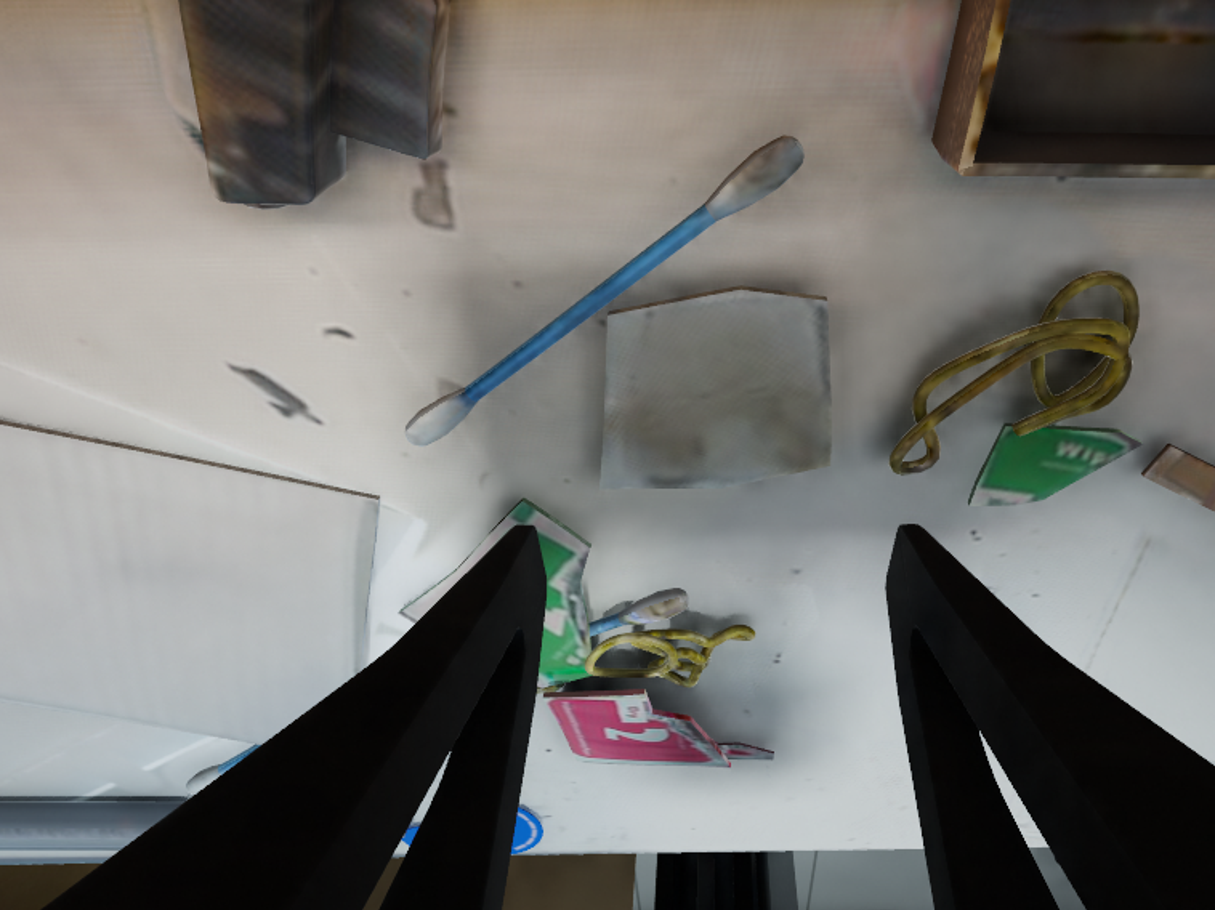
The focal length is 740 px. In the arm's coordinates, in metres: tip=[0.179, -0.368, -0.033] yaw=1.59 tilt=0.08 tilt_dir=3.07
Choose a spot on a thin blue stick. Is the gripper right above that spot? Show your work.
Thin blue stick: pixel (742, 181)
Spot straight below the gripper: (714, 451)
Offset right in the image ≈ 0.004 m
Offset up in the image ≈ 0.048 m
Image right, in the arm's axes = (cos(yaw), sin(yaw)) = (cos(1.59), sin(1.59)) = (-0.019, 1.000)
Image up, in the arm's axes = (-sin(yaw), cos(yaw)) = (-1.000, -0.019)
Move = offset right × image right + offset up × image up = 0.004 × (-0.019, 1.000) + 0.048 × (-1.000, -0.019) = (-0.048, 0.003) m
New position = tip + move = (0.179, -0.368) + (-0.048, 0.003) = (0.131, -0.365) m
Distance to move = √((-0.048)² + 0.003²) = 0.048 m
Lined up (within 0.02 m)? 0.048 ≥ 0.02, so no
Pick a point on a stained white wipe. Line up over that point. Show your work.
Stained white wipe: pixel (690, 391)
Spot straight below the gripper: (714, 451)
Offset right in the image ≈ -0.004 m
Offset up in the image ≈ 0.012 m
Image right, in the arm's axes = (cos(yaw), sin(yaw)) = (cos(1.59), sin(1.59)) = (-0.019, 1.000)
Image up, in the arm's axes = (-sin(yaw), cos(yaw)) = (-1.000, -0.019)
Move = offset right × image right + offset up × image up = -0.004 × (-0.019, 1.000) + 0.012 × (-1.000, -0.019) = (-0.012, -0.004) m
New position = tip + move = (0.179, -0.368) + (-0.012, -0.004) = (0.167, -0.372) m
Distance to move = √((-0.012)² + (-0.004)²) = 0.013 m
Lined up before moving (within 0.02 m)? 0.013 < 0.02, so yes
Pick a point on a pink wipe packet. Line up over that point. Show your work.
Pink wipe packet: pixel (589, 732)
Spot straight below the gripper: (714, 451)
Offset right in the image ≈ -0.030 m
Offset up in the image ≈ -0.078 m
Image right, in the arm's axes = (cos(yaw), sin(yaw)) = (cos(1.59), sin(1.59)) = (-0.019, 1.000)
Image up, in the arm's axes = (-sin(yaw), cos(yaw)) = (-1.000, -0.019)
Move = offset right × image right + offset up × image up = -0.030 × (-0.019, 1.000) + (-0.078) × (-1.000, -0.019) = (0.079, -0.029) m
New position = tip + move = (0.179, -0.368) + (0.079, -0.029) = (0.258, -0.397) m
Distance to move = √(0.079² + (-0.029)²) = 0.084 m
Lined up before moving (within 0.02 m)? 0.084 ≥ 0.02, so no
